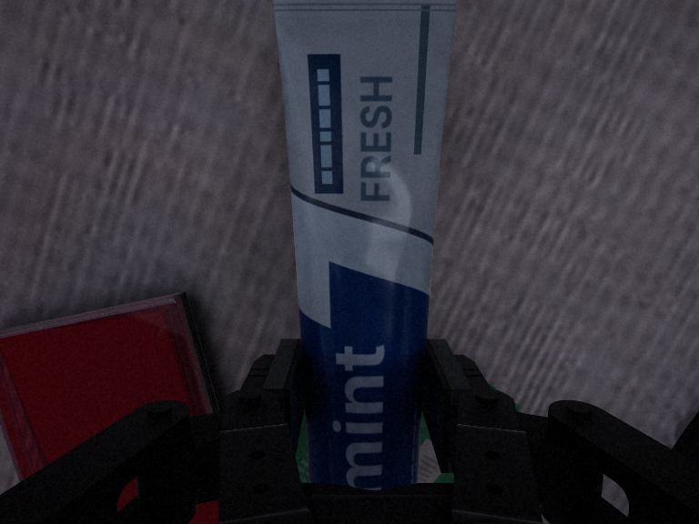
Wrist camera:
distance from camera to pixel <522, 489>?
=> It's 7.7 cm away.
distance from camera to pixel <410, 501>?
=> It's 8.3 cm away.
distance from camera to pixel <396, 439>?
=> It's 14.5 cm away.
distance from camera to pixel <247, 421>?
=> It's 10.6 cm away.
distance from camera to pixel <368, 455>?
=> It's 14.4 cm away.
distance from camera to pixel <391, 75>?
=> It's 13.7 cm away.
